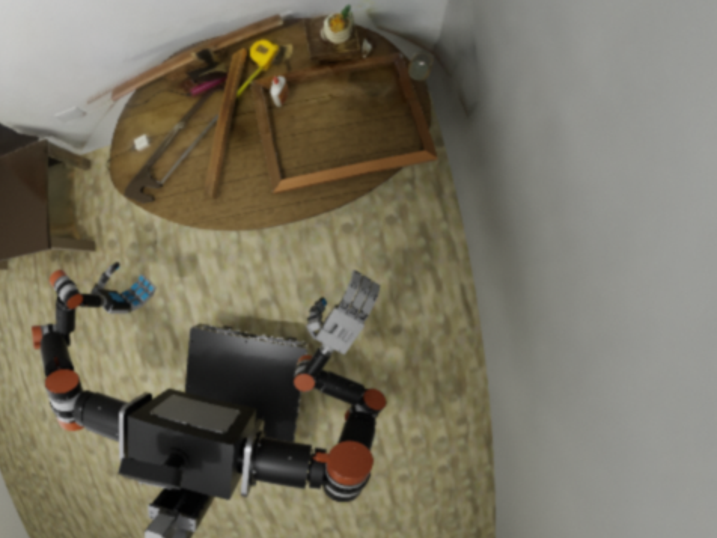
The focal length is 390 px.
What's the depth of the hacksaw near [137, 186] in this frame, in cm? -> around 114.3 cm
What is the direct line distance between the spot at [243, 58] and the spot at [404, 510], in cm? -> around 240.6 cm
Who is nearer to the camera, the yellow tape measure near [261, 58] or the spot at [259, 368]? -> the yellow tape measure near [261, 58]
